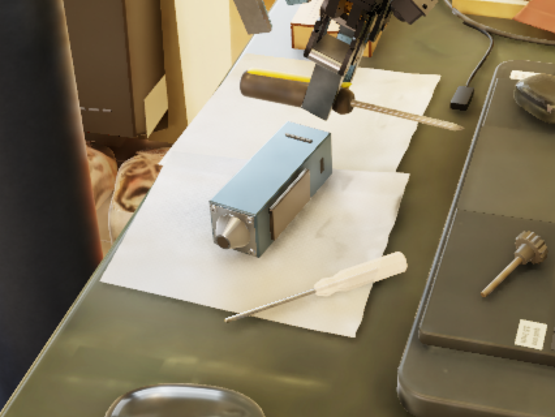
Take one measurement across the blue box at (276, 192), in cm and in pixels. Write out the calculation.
True size ≈ 5.8 cm
Opposite edges: (245, 164), (299, 212)
Size in the image = √((299 − 245)² + (212 − 164)²) = 72 px
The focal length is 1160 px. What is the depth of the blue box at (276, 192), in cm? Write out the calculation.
Depth = focal length × true size / size in the image = 1160 × 5.8 / 72 = 93.4 cm
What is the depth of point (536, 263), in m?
0.842
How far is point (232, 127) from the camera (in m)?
1.054
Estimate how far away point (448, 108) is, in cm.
108.6
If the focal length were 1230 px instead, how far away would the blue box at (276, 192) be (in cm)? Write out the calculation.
Depth = focal length × true size / size in the image = 1230 × 5.8 / 72 = 99.1 cm
